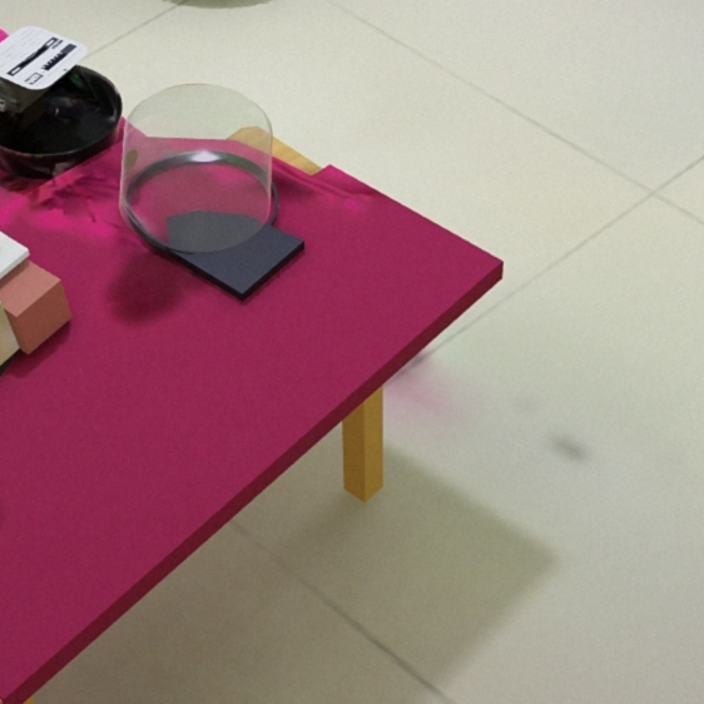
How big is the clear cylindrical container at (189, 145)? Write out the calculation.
Actual span: about 24.9 cm
Opposite edges: (172, 86), (231, 294)
Span in the image = sqrt((231 - 172)^2 + (294 - 86)^2) = 216 px
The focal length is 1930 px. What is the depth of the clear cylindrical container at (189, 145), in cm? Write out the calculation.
Depth = focal length * actual span / span in the image = 1930 * 24.9 / 216 = 222.5 cm
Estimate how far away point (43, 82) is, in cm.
223.0
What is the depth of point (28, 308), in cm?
203.0
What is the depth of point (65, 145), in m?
2.332
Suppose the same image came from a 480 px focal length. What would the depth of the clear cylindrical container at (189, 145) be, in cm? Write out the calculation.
Depth = focal length * actual span / span in the image = 480 * 24.9 / 216 = 55.3 cm
